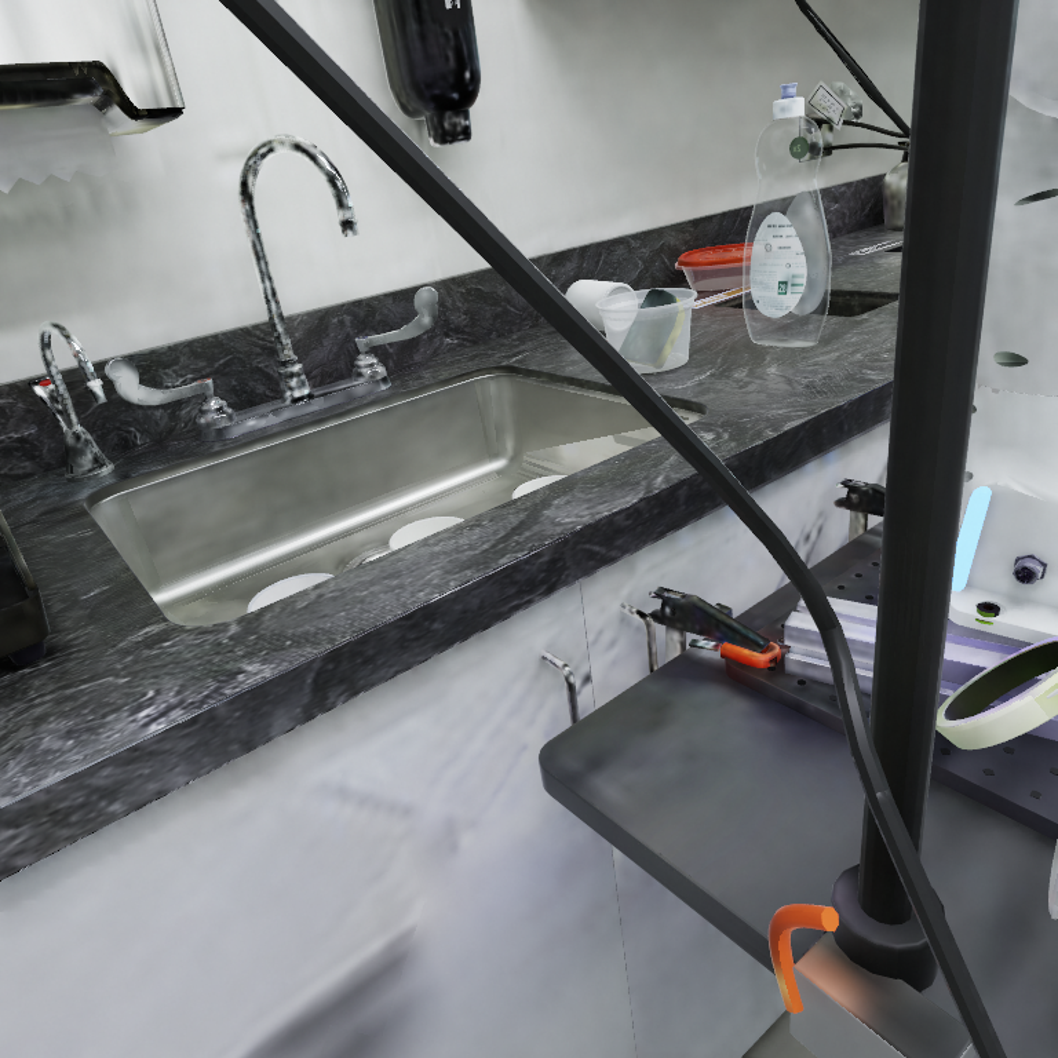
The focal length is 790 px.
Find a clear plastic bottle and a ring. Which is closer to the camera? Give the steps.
Clear plastic bottle: at (774, 254), depth ≈ 89.4 cm
Ring: at (1035, 663), depth ≈ 45.4 cm
Depths: 45.4 < 89.4
Closer to the camera: ring
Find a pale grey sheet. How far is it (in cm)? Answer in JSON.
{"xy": [51, 137], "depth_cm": 71.2}
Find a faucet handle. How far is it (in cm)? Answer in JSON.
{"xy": [124, 382], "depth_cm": 82.4}
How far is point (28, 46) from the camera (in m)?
0.624
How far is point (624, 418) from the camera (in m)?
0.892
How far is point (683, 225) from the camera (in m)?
1.368
